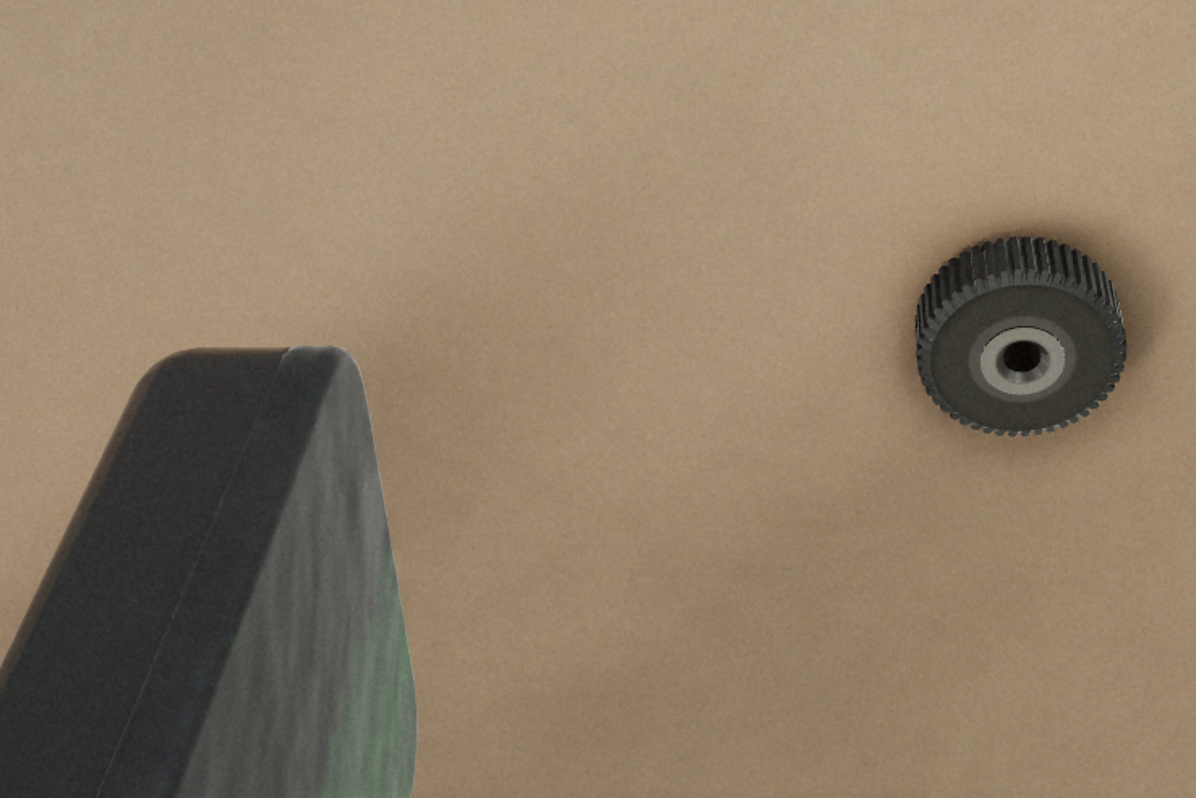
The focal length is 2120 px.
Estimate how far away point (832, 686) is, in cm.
24.2
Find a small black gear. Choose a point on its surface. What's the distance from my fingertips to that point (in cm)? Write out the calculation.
Where the fingertips would meet: at (945, 516), depth ≈ 8.3 cm
Small black gear: at (997, 313), depth ≈ 20.4 cm
Ahead = object depth - fingertip depth = 20.4 - 8.3 = 12.1 cm
Right of the fingertips ≈ 0.9 cm
Down from the fingertips ≈ -0.2 cm
Total distance = √(ahead² + right² + down²) = √(12.1² + 0.9² + (-0.2)²) = 12.1 cm
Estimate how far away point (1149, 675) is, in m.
0.241
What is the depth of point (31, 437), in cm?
22.1
